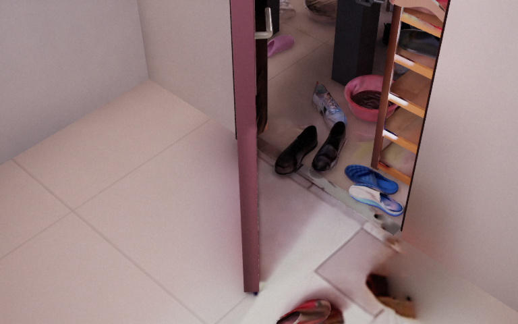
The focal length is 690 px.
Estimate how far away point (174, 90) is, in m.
3.283
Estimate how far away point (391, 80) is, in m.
2.594
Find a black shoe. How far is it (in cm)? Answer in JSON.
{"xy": [301, 144], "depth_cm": 293.4}
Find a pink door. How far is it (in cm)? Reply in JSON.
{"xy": [247, 112], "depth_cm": 187.8}
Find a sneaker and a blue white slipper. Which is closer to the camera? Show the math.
Sneaker: pixel (330, 107), depth ≈ 310.4 cm
Blue white slipper: pixel (368, 194), depth ≈ 276.4 cm
Depths: 276.4 < 310.4
Closer to the camera: blue white slipper
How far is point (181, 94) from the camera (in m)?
3.255
